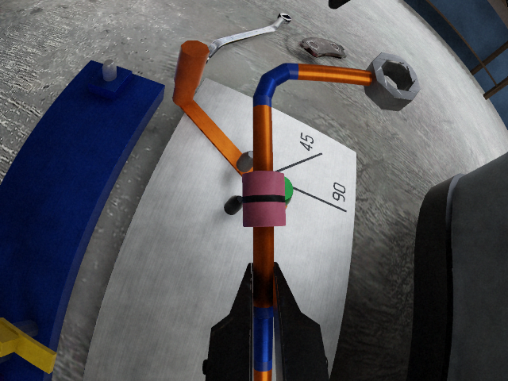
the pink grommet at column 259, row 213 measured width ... 16 millimeters
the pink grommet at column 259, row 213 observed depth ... 87 millimeters
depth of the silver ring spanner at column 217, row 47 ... 281 millimeters
